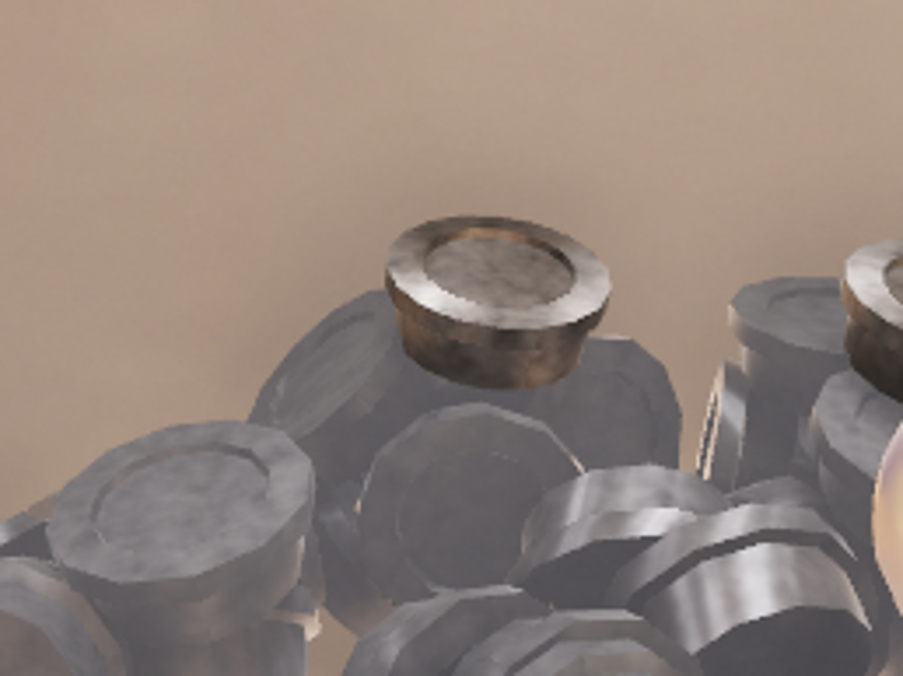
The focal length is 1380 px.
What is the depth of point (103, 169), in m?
0.143
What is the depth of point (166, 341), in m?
0.158
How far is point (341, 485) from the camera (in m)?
0.151
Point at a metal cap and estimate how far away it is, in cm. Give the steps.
Position in the image: (544, 285)
Edge pixels: (392, 302), (608, 302)
Size in pixels = 608 − 392 = 216 px
Actual size ≈ 2.2 cm
Distance = focal length × actual size ÷ size in pixels = 1380 × 2.2 ÷ 216 = 14.1 cm
